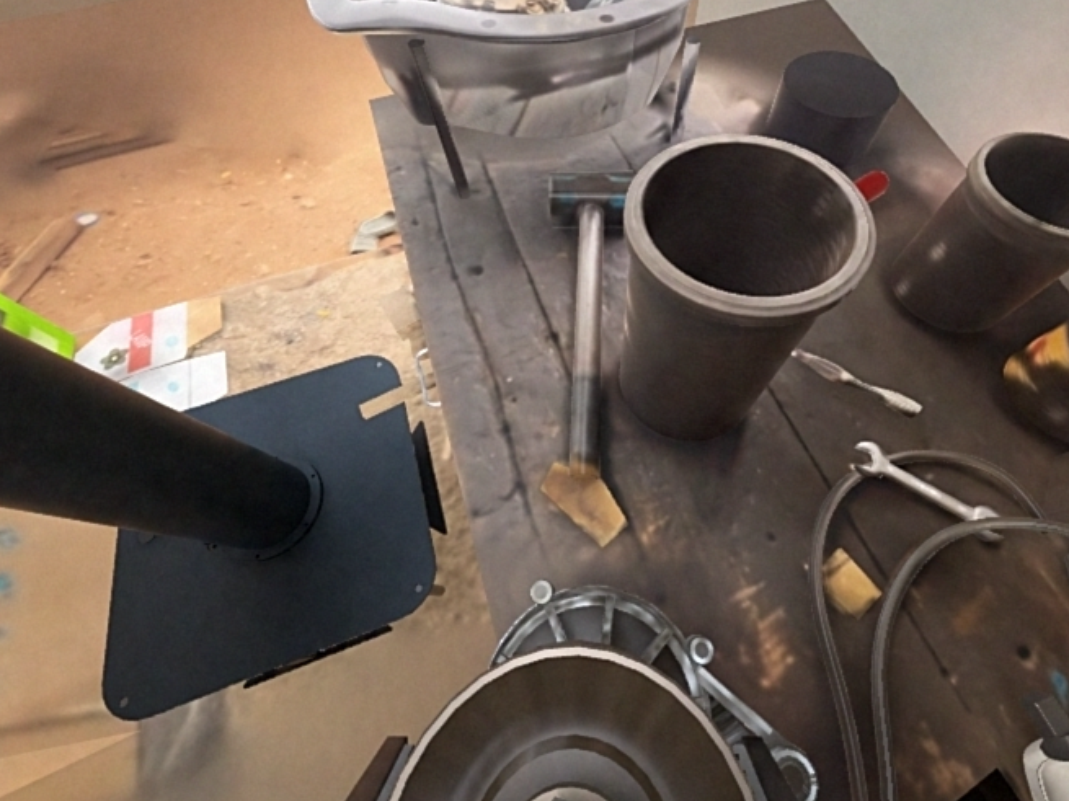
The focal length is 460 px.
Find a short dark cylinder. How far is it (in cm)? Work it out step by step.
Location: (842, 124)
Endpoints: (780, 82), (881, 125)
Span in pixels = √((881 − 780)² + (125 − 82)²) = 110 px
Physical span ≈ 11.2 cm
Distance = focal length × physical span ÷ span in pixels = 460 × 11.2 ÷ 110 = 46.8 cm
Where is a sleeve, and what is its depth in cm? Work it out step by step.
Location: (1061, 207)
Endpoints: (968, 163), (1047, 285)
Span in pixels = √((1047 − 968)² + (285 − 163)²) = 145 px
Physical span ≈ 11.0 cm
Distance = focal length × physical span ÷ span in pixels = 460 × 11.0 ÷ 145 = 34.9 cm
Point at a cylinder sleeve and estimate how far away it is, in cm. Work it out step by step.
Location: (779, 209)
Endpoints: (620, 377), (812, 153)
Span in pixels = √((812 − 620)² + (377 − 153)²) = 295 px
Physical span ≈ 18.3 cm
Distance = focal length × physical span ÷ span in pixels = 460 × 18.3 ÷ 295 = 28.5 cm
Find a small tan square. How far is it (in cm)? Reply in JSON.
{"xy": [852, 589], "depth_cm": 31.0}
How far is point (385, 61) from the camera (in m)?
0.384
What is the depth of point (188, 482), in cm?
59.2
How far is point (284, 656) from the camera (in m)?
0.737
